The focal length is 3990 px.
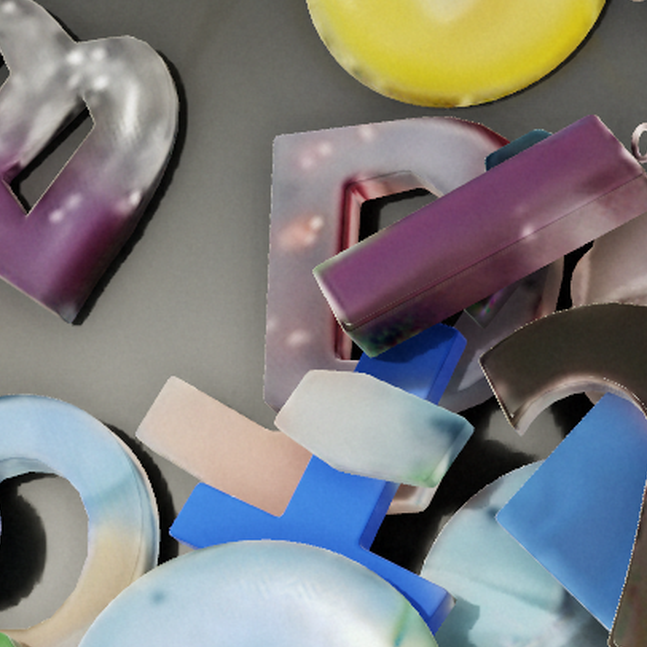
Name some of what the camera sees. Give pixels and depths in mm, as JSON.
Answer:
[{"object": "pale whitish charm", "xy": [373, 435], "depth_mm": 567}]

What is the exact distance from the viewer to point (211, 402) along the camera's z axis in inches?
23.16

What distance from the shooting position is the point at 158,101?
608 mm

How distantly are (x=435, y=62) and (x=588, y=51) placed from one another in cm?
2.3

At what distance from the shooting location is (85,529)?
59.8 centimetres

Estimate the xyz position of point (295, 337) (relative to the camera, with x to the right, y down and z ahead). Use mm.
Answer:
(-4, 2, 587)

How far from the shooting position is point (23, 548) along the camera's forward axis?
0.600 m

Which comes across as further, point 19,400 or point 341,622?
point 19,400

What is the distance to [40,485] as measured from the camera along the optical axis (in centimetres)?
60.2

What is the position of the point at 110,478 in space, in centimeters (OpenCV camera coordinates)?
(-3.1, 2.3, 58.9)

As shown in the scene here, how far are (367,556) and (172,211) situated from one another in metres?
0.071

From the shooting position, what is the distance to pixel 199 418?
588 millimetres

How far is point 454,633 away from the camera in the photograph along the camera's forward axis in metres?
0.571

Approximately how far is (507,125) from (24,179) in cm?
7.7

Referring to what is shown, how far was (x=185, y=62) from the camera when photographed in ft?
2.019

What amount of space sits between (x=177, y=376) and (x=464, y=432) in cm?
5.5
